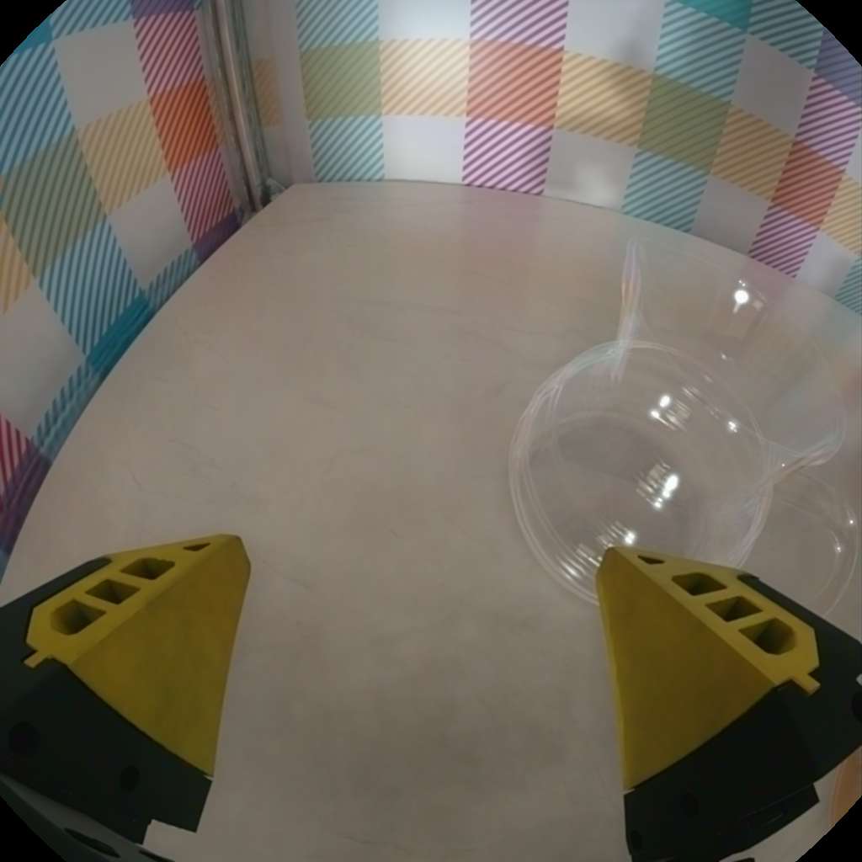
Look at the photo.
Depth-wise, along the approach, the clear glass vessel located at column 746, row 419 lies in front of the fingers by 4.3 cm.
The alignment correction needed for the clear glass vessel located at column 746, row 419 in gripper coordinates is 12.9 cm right and 2.0 cm up.
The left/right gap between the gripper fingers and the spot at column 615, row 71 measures 17.2 cm right.
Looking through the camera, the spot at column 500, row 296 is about 23.6 cm away.
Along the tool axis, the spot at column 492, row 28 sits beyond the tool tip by 29.4 cm.
